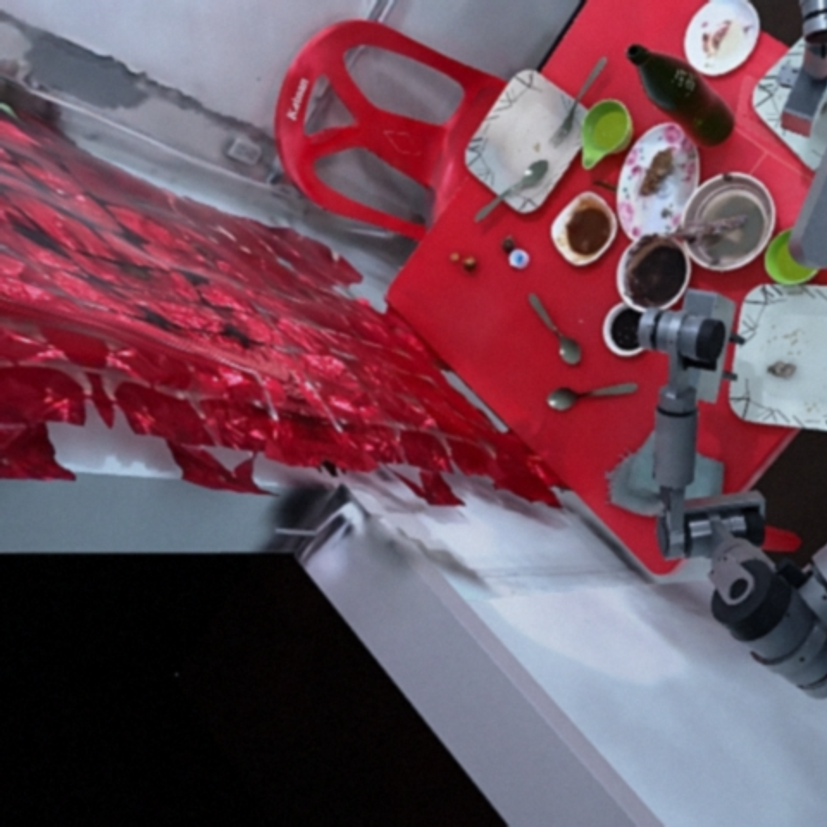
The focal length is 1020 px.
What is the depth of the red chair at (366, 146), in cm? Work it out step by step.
Real size ≈ 39.4 cm
Edges: (336, 213), (415, 41)
Apparent size = √((415 − 336)² + (213 − 41)²) = 189 px
Depth = focal length × real size / apparent size = 1020 × 39.4 / 189 = 212.6 cm
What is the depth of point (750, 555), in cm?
120.2
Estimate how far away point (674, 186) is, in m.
1.657
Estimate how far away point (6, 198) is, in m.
1.210
